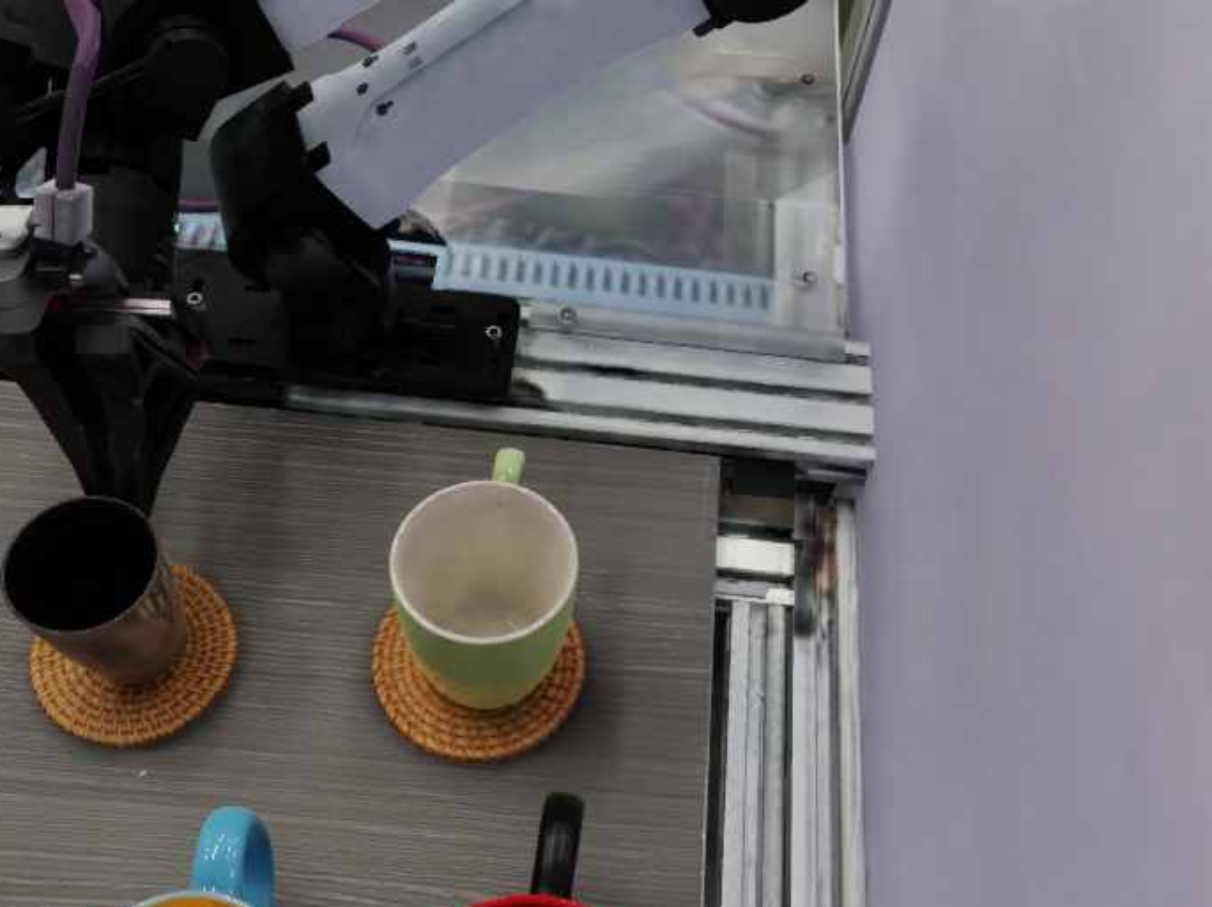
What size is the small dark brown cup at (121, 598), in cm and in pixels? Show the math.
True size ≈ 9.5 cm
Endpoints: (24, 525), (185, 646)
Apparent size = sqrt((185 - 24)^2 + (646 - 525)^2) = 201 px
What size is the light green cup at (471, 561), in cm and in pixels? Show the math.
True size ≈ 9.9 cm
Endpoints: (430, 495), (544, 677)
Apparent size = sqrt((544 - 430)^2 + (677 - 495)^2) = 215 px
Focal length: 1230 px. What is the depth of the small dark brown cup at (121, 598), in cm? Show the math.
Distance = focal length * true size / apparent size = 1230 * 9.5 / 201 = 58.1 cm
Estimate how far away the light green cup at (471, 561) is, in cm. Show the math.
Distance = focal length * true size / apparent size = 1230 * 9.9 / 215 = 56.6 cm
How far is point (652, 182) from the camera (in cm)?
81.5
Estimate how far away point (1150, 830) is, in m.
0.347
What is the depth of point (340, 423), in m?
0.700
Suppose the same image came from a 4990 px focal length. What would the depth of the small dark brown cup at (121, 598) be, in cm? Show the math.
Distance = focal length * true size / apparent size = 4990 * 9.5 / 201 = 235.8 cm
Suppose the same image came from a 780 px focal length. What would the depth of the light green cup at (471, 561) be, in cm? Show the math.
Distance = focal length * true size / apparent size = 780 * 9.9 / 215 = 35.9 cm
